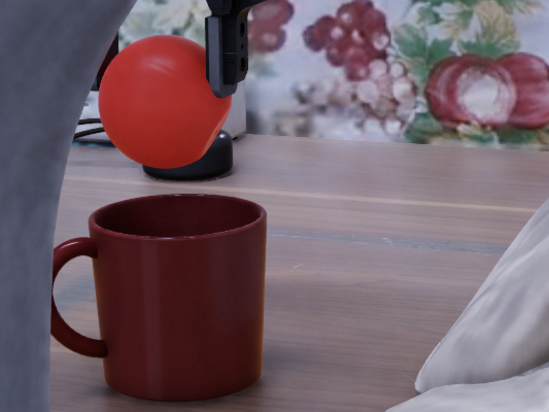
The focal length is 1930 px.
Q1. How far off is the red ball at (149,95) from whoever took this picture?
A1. 86.6 cm

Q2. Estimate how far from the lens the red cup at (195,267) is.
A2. 87.9 cm

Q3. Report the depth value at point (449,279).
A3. 108.5 cm

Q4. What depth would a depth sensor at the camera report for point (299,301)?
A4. 105.1 cm

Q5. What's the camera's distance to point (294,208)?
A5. 125.0 cm

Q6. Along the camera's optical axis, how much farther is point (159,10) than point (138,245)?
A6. 62.5 cm

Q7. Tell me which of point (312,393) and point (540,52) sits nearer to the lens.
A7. point (312,393)

